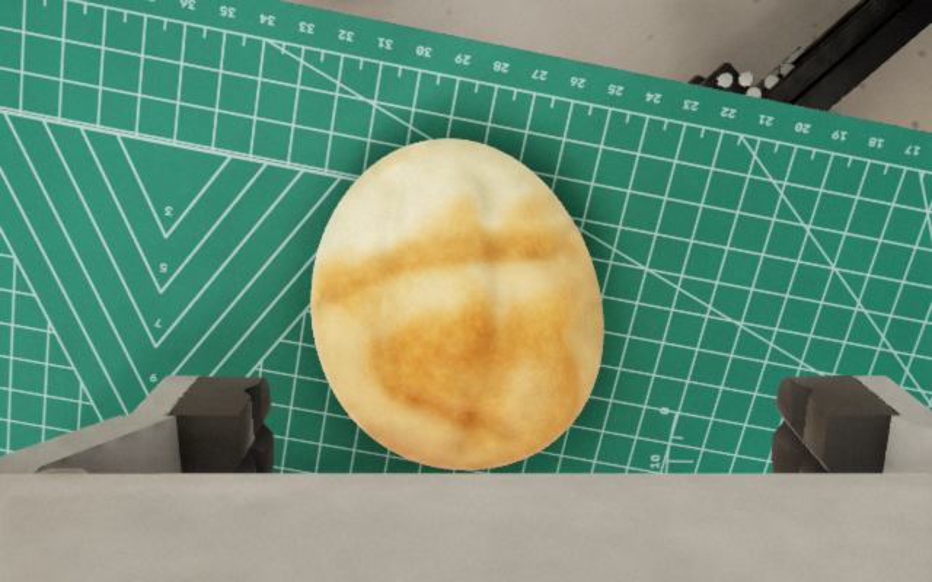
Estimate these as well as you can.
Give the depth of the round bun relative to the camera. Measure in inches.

About 7.3 inches

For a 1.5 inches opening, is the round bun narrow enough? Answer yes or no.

No

